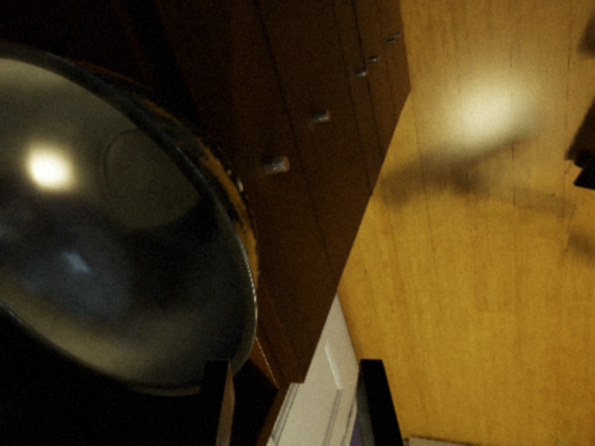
- Exercise: find the lateral displacement from the fingertips to the surface at 241,155. Give it in inches.
= 1.5 left
- Determine the left-right offset of the cabinet drawer seen at 303,90 from the fingertips. Give it in inches.
= 0.3 right
- how far to the surface at 179,177 from the fingertips
Give it in inches. Just the number.
= 6.0
- Figure out the distance from the fingertips to the surface at 16,87. Give it in inches. Just the number.
= 7.7
